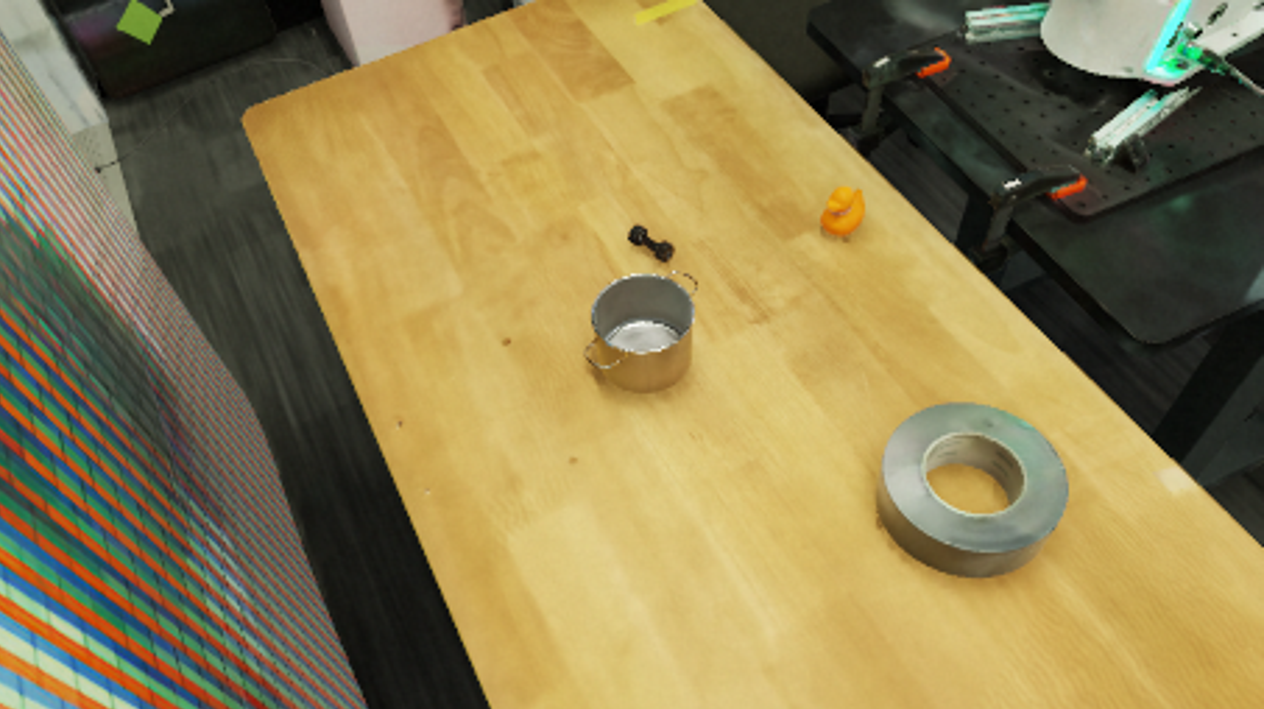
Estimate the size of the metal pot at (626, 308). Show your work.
Real size ≈ 11.4 cm
Edge pixels: (635, 393), (643, 274)
Size in the image = sqrt((643 - 635)^2 + (393 - 274)^2) = 119 px
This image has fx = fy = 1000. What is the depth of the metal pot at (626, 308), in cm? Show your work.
Depth = focal length * real size / size in the image = 1000 * 11.4 / 119 = 95.8 cm
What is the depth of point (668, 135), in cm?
115.0
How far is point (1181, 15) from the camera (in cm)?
96.2
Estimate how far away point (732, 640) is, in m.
0.794
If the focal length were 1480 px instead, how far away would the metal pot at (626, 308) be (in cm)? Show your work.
Depth = focal length * real size / size in the image = 1480 * 11.4 / 119 = 141.8 cm
